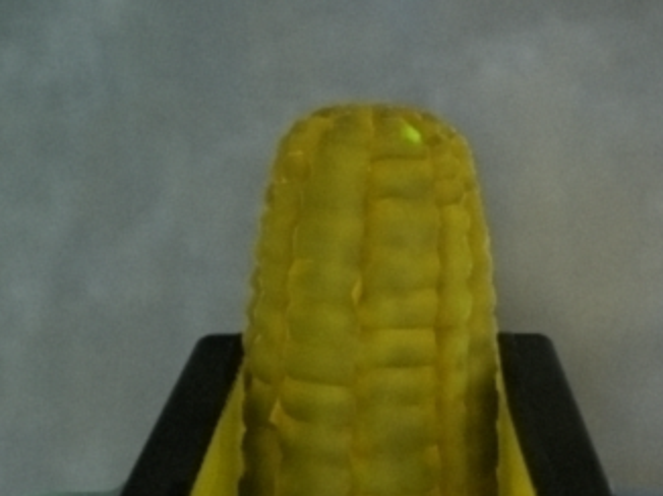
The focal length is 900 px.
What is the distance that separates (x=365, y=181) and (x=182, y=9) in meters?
0.10

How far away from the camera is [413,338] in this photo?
0.292ft

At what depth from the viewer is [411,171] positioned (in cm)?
8.9

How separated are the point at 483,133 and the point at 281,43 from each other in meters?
0.05

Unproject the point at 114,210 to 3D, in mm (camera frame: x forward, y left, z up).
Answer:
(189, 44, 8)

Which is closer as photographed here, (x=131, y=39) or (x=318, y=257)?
(x=318, y=257)

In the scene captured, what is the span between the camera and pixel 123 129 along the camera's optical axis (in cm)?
18.9

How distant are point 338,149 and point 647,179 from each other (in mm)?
55

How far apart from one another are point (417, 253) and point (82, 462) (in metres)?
0.12

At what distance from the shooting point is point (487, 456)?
9.4 centimetres

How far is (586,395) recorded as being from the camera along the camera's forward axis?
12.8 cm

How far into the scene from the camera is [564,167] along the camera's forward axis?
0.13 metres

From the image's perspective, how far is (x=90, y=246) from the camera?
0.19 m

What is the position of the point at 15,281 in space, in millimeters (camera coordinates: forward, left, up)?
(207, 70, -7)

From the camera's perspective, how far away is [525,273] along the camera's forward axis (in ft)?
0.44
